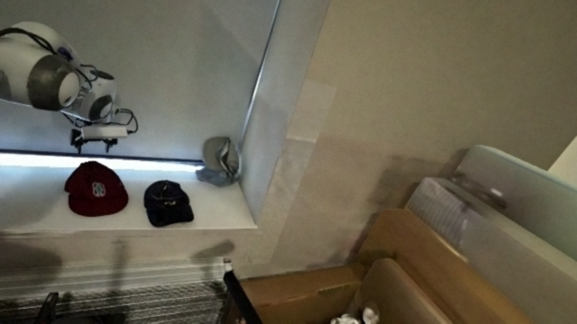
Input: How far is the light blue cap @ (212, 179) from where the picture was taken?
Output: 129 centimeters
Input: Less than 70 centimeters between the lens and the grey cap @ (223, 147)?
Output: no
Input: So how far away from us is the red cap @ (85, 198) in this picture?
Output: 95 centimeters
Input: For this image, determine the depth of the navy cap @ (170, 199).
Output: 107 centimeters
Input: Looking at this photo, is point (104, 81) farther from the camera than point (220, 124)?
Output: no
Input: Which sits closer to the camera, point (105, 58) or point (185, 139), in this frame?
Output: point (105, 58)
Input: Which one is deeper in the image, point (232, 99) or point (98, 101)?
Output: point (232, 99)
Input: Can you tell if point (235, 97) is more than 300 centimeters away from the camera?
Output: no
